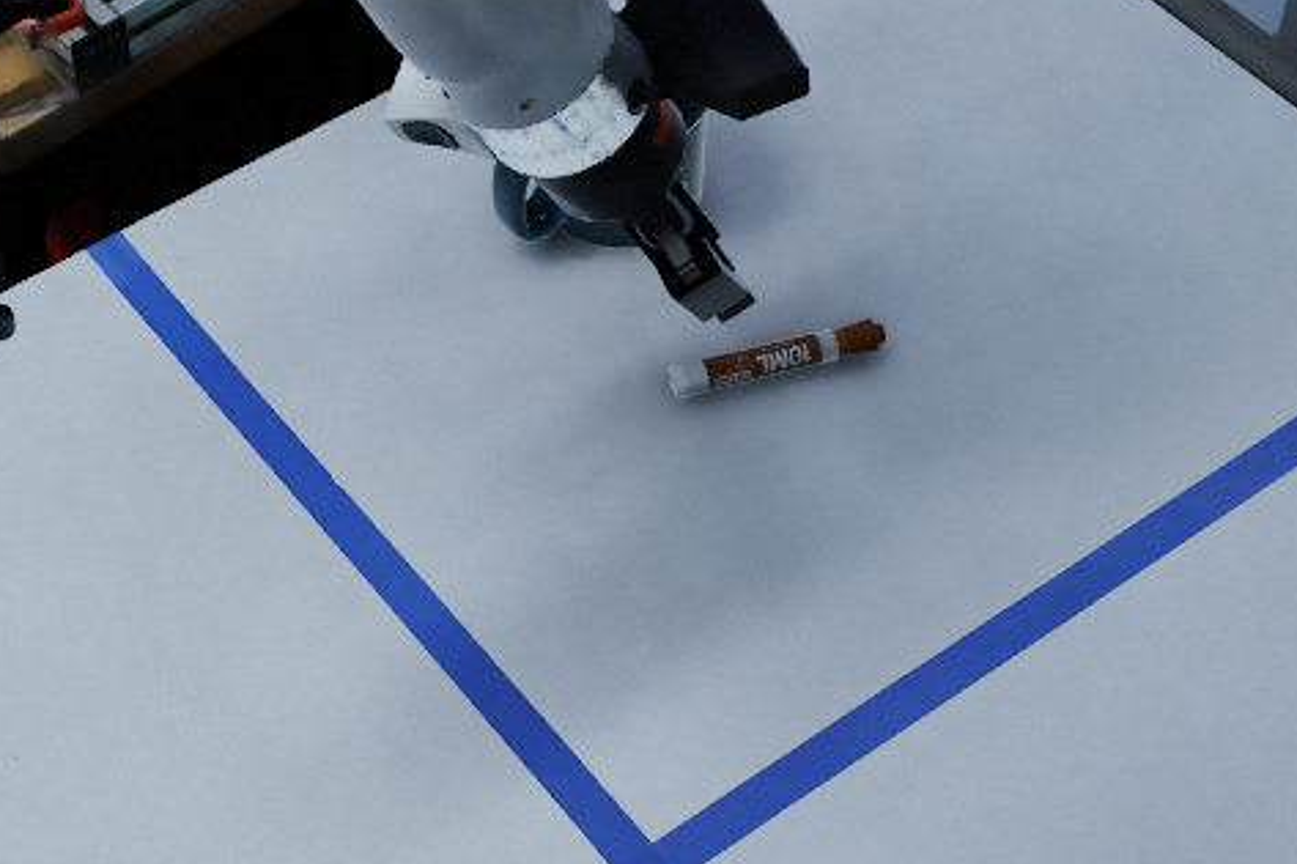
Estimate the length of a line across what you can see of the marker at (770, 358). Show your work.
True span ≈ 9.3 cm
Opposite edges: (669, 383), (836, 342)
Span in pixels = sqrt((836 - 669)^2 + (383 - 342)^2) = 172 px
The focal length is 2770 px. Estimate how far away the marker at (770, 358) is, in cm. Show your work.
Depth = focal length * true span / span in pixels = 2770 * 9.3 / 172 = 149.8 cm
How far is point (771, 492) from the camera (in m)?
1.451
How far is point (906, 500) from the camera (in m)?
1.445
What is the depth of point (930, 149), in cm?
161.0
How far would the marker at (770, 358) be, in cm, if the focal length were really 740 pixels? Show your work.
Depth = focal length * true span / span in pixels = 740 * 9.3 / 172 = 40.0 cm
